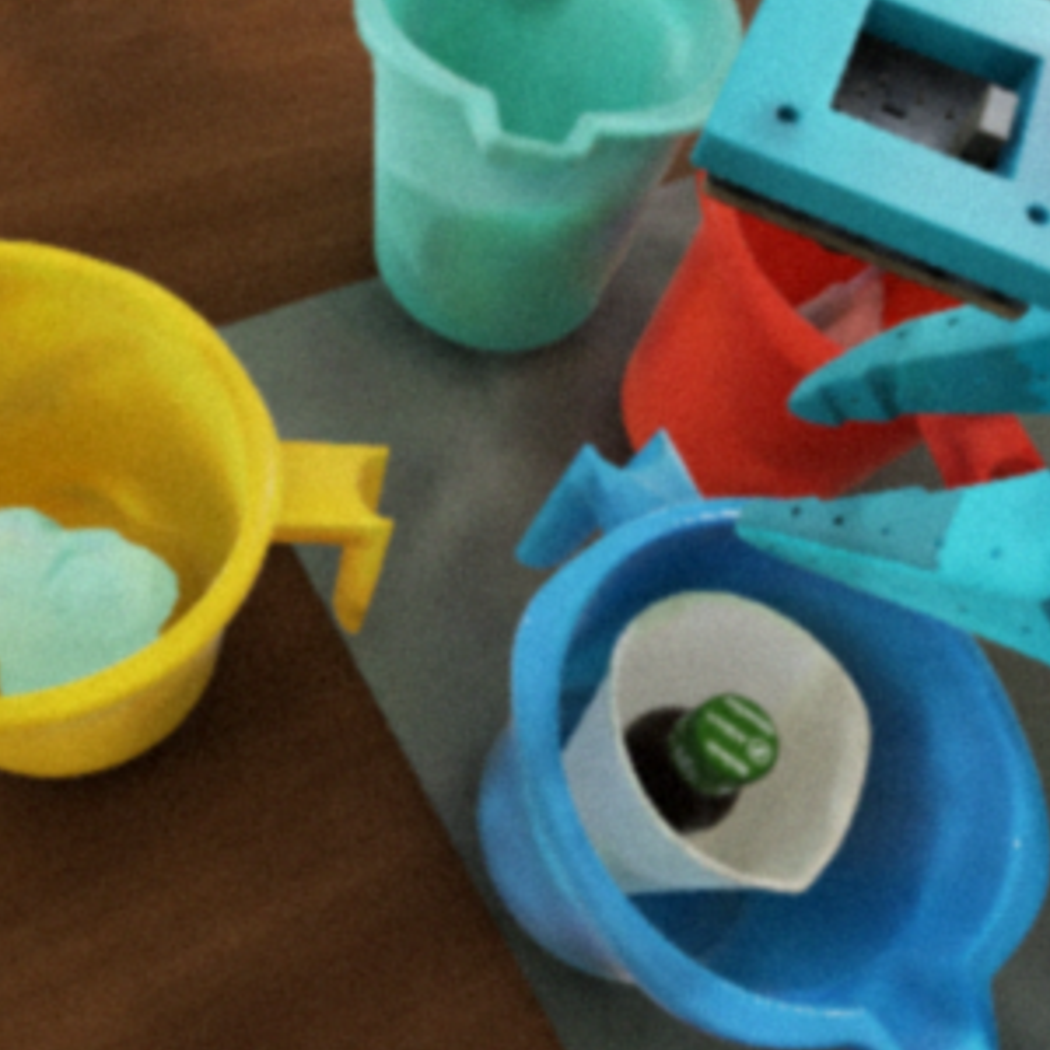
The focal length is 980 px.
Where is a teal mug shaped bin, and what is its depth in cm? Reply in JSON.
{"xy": [530, 47], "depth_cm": 37.8}
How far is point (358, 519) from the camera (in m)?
0.232
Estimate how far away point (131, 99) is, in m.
0.419
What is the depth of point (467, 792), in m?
0.326
